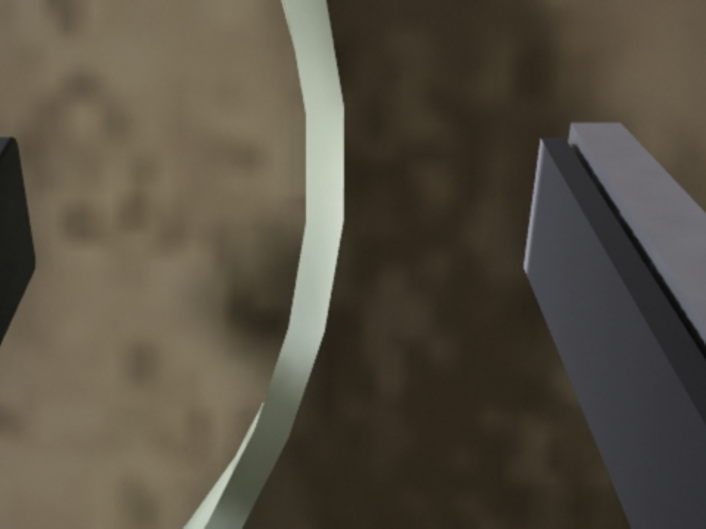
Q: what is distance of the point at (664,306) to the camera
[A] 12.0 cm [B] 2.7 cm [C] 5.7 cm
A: [C]
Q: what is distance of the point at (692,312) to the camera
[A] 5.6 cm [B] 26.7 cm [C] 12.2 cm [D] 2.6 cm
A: [A]
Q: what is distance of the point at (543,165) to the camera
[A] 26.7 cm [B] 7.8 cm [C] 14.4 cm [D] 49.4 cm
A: [B]
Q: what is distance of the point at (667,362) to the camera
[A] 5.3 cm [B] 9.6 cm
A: [A]
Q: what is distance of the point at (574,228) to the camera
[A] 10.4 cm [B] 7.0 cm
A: [B]
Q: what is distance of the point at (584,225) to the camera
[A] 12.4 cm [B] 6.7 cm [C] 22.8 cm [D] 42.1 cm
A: [B]
